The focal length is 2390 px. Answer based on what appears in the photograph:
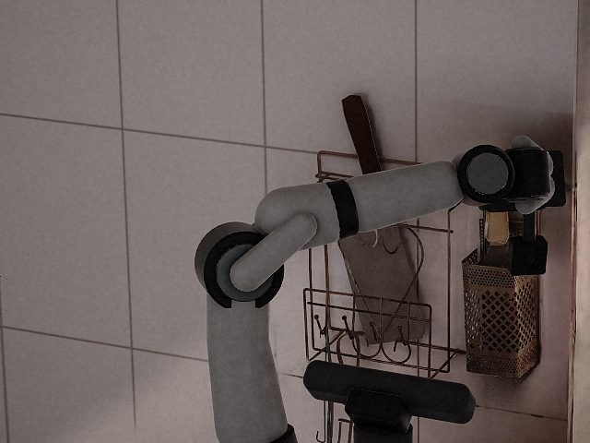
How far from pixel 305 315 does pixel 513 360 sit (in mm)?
263

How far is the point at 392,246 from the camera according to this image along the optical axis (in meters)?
2.956

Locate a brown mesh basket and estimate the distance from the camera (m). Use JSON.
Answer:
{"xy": [494, 290], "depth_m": 2.856}

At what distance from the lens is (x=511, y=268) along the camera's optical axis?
274.4 centimetres

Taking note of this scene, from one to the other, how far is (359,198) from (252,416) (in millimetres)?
261

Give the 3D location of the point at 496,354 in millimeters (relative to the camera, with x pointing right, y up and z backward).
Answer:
(243, -161, -2884)

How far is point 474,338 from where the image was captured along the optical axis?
2.892 meters

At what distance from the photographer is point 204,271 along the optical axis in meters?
2.543

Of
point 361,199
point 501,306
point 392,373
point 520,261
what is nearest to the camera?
point 392,373

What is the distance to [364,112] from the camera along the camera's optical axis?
2.915m

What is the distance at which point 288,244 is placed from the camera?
2533 mm

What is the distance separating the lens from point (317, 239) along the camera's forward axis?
2.565m

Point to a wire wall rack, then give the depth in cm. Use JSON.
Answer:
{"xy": [447, 348], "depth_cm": 291.3}

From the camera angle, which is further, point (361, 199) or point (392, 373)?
point (361, 199)

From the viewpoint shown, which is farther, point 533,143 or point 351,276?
point 351,276

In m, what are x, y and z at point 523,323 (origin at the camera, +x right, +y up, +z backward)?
(0.278, -0.124, -2.918)

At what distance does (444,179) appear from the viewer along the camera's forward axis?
2.586m

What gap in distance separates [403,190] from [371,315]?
0.402 metres

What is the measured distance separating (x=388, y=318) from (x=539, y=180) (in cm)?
42.3
